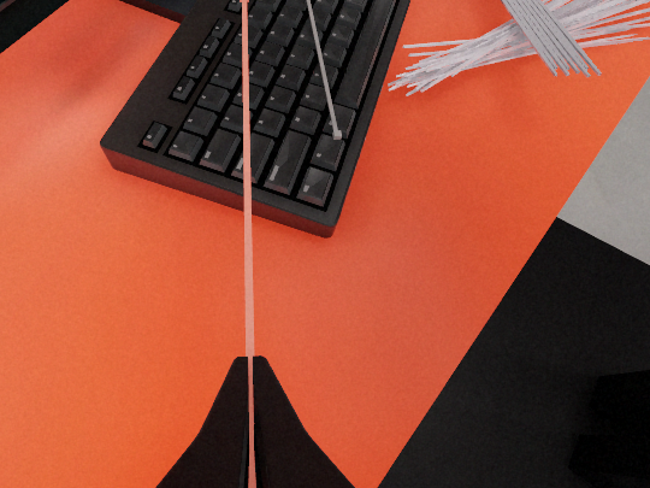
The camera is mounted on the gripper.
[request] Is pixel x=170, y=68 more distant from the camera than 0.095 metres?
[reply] Yep
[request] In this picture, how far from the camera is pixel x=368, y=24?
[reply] ~0.270 metres
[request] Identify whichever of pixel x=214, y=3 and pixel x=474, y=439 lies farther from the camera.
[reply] Pixel x=474, y=439
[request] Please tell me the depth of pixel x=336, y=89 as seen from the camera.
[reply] ~0.250 metres
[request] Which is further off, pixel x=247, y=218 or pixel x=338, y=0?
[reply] Pixel x=338, y=0
